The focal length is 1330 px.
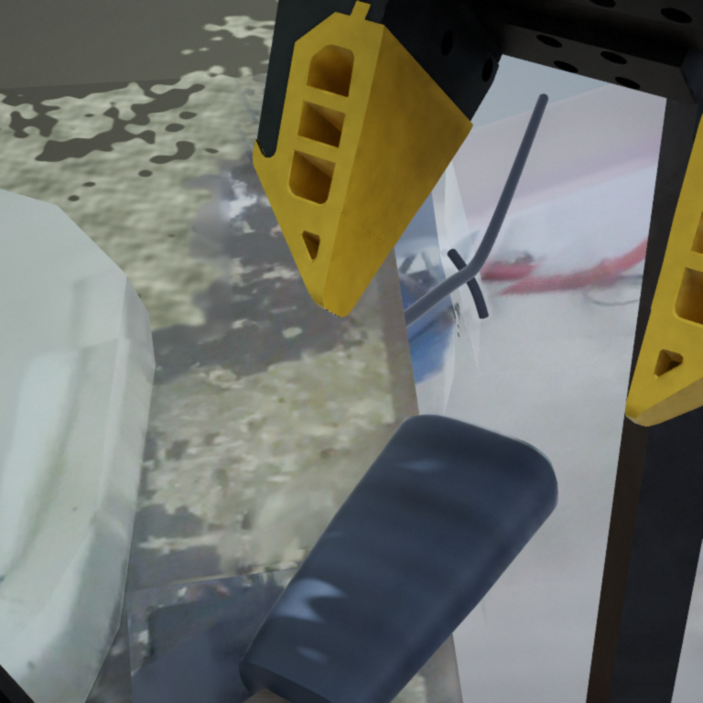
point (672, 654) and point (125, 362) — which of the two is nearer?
point (125, 362)

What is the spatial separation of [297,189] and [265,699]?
109 mm

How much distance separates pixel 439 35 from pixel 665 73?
0.166ft

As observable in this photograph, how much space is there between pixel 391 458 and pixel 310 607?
45 millimetres

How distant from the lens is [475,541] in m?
0.285

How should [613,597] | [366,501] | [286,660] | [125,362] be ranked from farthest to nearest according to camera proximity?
[613,597]
[125,362]
[366,501]
[286,660]

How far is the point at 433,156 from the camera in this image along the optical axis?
311mm

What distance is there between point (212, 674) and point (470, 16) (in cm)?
15.8

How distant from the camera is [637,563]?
2.572ft

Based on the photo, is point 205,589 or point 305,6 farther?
point 205,589

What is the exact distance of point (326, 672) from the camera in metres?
0.264

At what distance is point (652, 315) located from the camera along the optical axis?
0.252 m

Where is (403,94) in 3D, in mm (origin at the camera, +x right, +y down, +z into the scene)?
(11, -56, 288)

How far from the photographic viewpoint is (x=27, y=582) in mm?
271

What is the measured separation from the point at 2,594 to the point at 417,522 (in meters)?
0.088

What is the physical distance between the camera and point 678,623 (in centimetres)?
81.9

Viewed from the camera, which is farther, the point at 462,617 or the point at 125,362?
the point at 125,362

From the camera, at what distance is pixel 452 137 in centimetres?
31.6

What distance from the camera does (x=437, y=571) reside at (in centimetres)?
28.0

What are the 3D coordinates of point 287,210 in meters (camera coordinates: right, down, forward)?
(-0.014, -0.031, 0.291)

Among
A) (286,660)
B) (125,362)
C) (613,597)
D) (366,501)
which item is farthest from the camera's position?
(613,597)

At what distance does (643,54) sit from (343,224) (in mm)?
75

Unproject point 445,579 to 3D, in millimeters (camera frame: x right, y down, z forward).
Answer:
(20, 48, 279)
